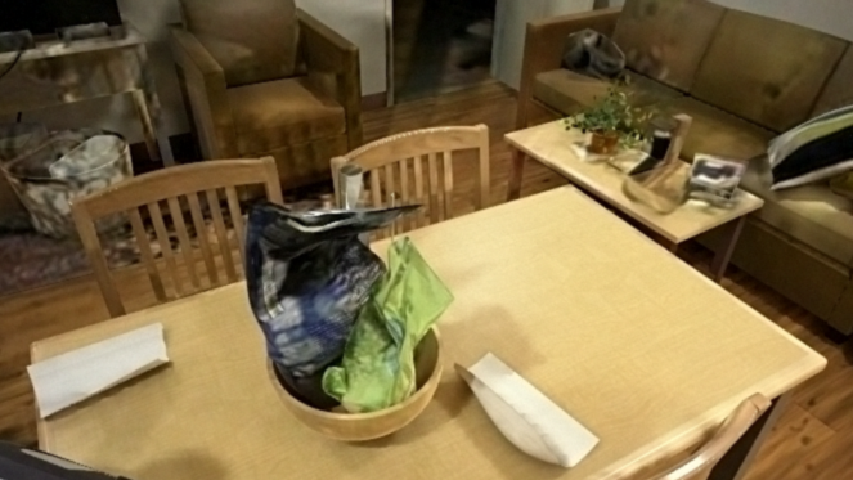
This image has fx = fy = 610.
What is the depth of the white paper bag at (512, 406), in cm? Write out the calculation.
True span ≈ 24.1 cm
Edges: (461, 365), (579, 460)
Span in the image = √((579 − 461)² + (460 − 365)²) = 151 px
Depth = focal length × true span / span in the image = 610 × 24.1 / 151 = 97.4 cm
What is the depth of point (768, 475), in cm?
185.9
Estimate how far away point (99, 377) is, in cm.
107.3
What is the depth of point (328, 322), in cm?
92.1
